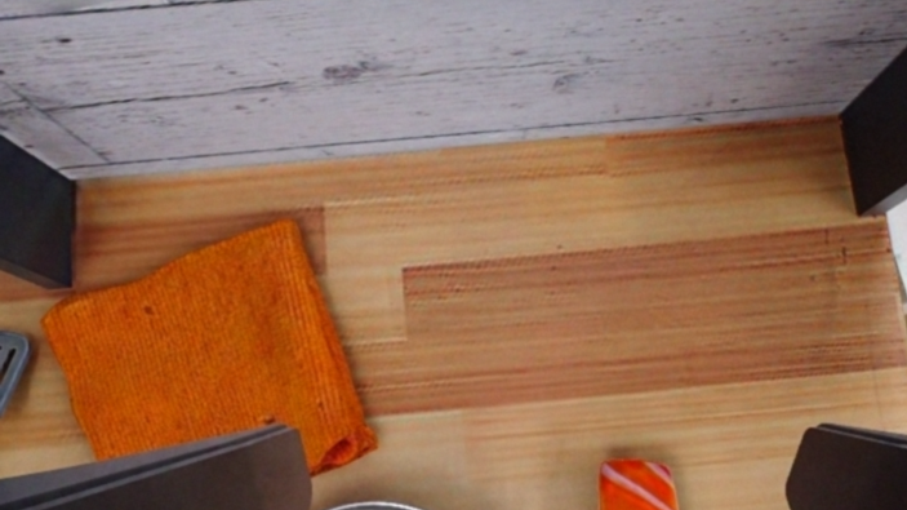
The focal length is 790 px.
1. What side-to-side motion aligns the claw with pixel (x=324, y=230)? Tell me briefly.
7.8 centimeters to the left.
2. Along the gripper's pointing direction, how far is the fingertip plane from pixel (x=689, y=150)? Tell me briefly.
About 24.4 centimeters.
3. Is pixel (x=689, y=150) left or right of the robot hand? Tell me briefly.
Going by the photo, right.
4. How far apart sideways are the gripper tips and pixel (x=141, y=212), and in what direction? Tell me briefly.
About 15.6 centimeters to the left.
